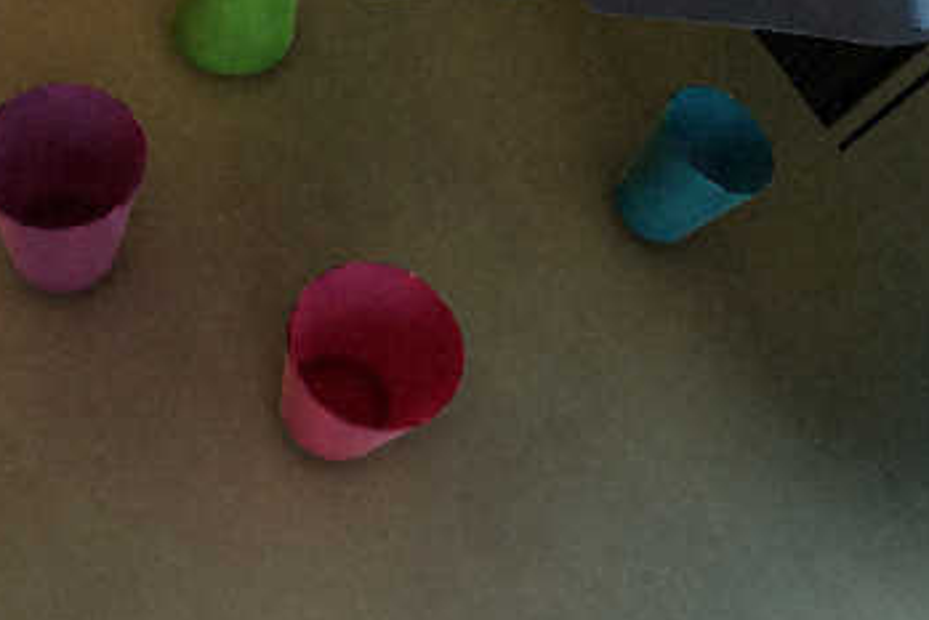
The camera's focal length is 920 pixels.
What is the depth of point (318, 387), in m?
0.444
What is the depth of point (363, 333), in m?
0.434
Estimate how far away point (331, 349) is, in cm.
44.5
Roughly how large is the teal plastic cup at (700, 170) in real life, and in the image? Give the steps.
True span: about 10.1 cm
Endpoints: (656, 241), (742, 104)
Span in pixels = sqrt((742 - 656)^2 + (241 - 104)^2) = 162 px
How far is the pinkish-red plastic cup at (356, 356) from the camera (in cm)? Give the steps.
True span: about 8.3 cm
Endpoints: (282, 394), (449, 310)
Span in pixels = sqrt((449 - 282)^2 + (394 - 310)^2) = 187 px
Distance = focal length * true span / span in pixels = 920 * 8.3 / 187 = 40.8 cm
